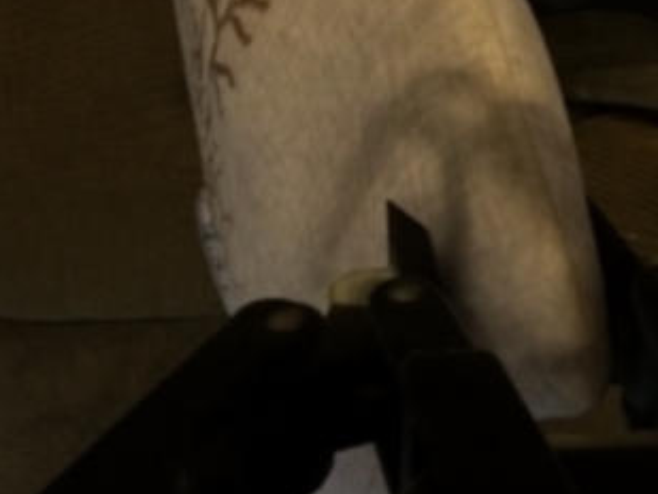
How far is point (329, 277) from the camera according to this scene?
19.9cm

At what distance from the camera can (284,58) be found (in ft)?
0.68

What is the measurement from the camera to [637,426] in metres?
0.13

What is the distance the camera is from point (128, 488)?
89 millimetres

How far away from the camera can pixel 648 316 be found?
11.6 centimetres

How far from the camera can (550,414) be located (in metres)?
0.14

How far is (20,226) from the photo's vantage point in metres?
0.78

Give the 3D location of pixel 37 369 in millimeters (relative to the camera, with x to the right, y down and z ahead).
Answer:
(-294, 119, 848)

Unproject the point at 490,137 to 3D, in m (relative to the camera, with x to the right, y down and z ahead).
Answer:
(0.029, -0.020, 0.144)

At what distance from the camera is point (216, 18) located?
247 millimetres

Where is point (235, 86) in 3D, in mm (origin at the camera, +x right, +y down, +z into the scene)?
(-28, -48, 235)

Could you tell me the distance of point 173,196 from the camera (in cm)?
80.5
